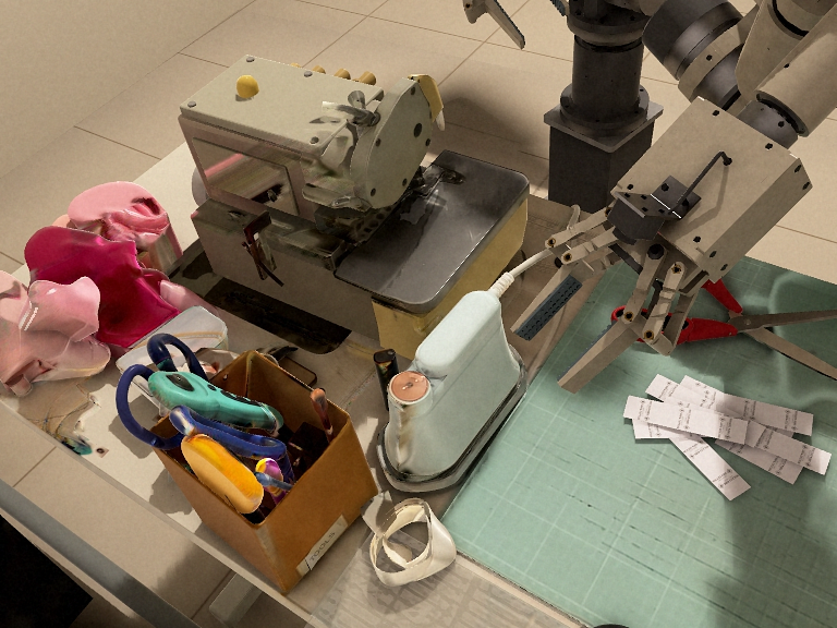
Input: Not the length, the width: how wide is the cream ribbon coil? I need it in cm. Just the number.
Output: 6
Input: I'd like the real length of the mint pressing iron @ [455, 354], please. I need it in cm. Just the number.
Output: 17
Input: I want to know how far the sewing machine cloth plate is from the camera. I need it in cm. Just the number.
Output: 78
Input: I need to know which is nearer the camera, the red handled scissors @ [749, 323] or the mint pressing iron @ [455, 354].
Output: mint pressing iron
